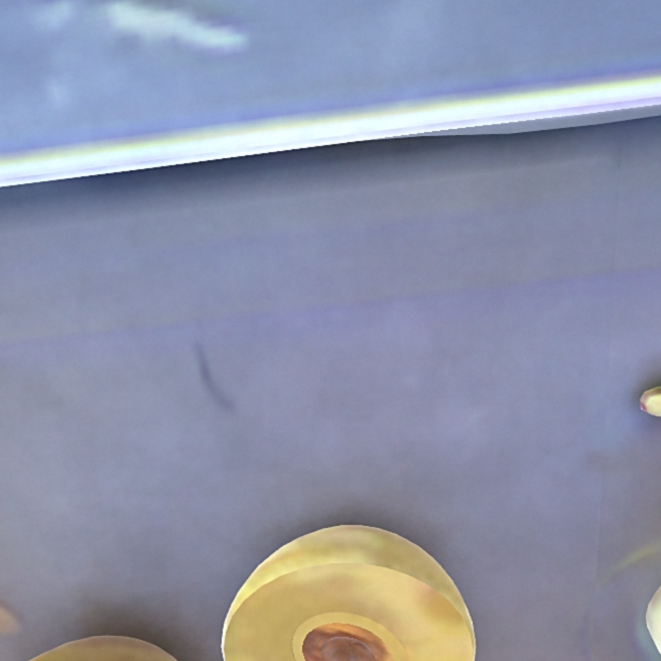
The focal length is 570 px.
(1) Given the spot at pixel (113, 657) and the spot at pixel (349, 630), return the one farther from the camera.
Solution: The spot at pixel (113, 657).
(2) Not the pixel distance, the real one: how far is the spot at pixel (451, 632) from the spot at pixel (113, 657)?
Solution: Roughly 3.8 in.
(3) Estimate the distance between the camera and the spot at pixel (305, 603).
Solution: Roughly 5.1 in.
